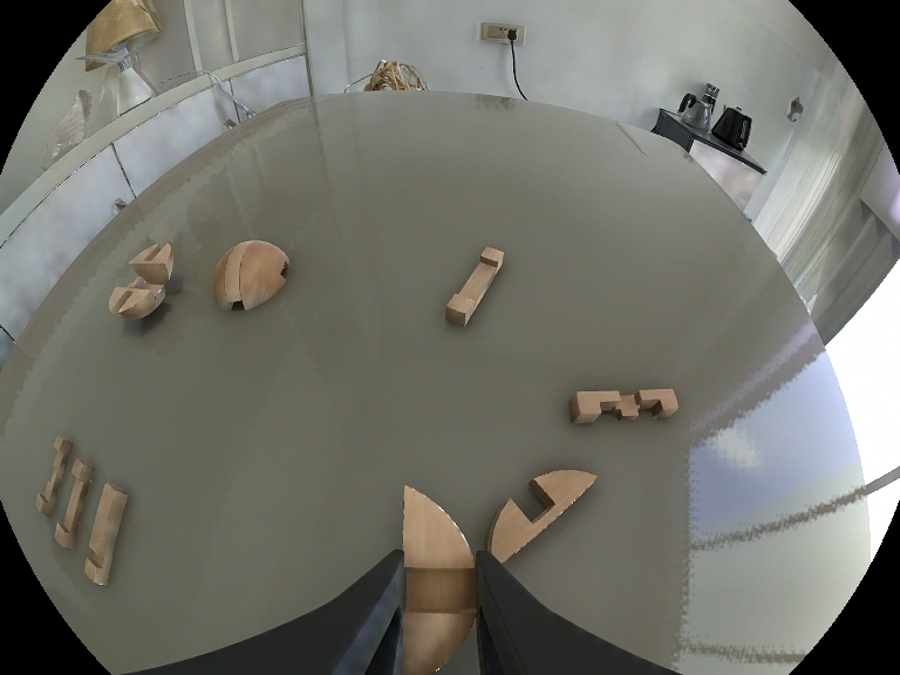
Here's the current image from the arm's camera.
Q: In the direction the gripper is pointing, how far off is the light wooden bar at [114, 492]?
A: 1.8 cm
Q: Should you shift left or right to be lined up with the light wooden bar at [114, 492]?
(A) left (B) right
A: A
